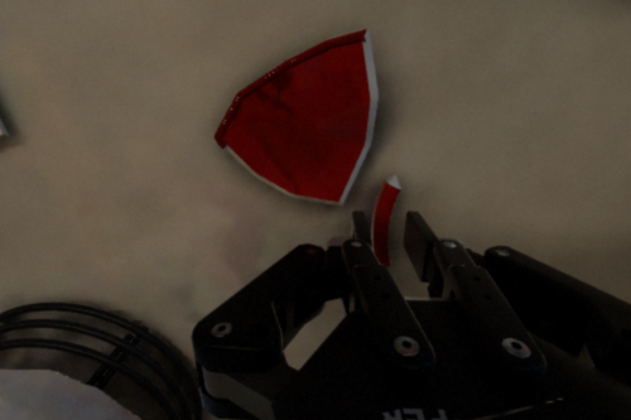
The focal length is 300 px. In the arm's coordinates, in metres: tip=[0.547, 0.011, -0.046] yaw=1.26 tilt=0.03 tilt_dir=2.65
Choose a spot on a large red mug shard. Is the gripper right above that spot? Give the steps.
Large red mug shard: pixel (323, 136)
Going straight down, the gripper lands at: (379, 219)
Error right in the picture ≈ -0.035 m
Error up in the picture ≈ 0.049 m
Picture right, in the arm's axes = (cos(yaw), sin(yaw)) = (cos(1.26), sin(1.26)) = (0.306, 0.952)
Picture up, in the arm's axes = (-sin(yaw), cos(yaw)) = (-0.952, 0.306)
Move = error right × picture right + error up × picture up = -0.035 × (0.306, 0.952) + 0.049 × (-0.952, 0.306) = (-0.057, -0.018) m
New position = tip + move = (0.547, 0.011) + (-0.057, -0.018) = (0.490, -0.007) m
Length of the move = √((-0.057)² + (-0.018)²) = 0.060 m
Lined up (within 0.02 m)? 0.060 ≥ 0.02, so no
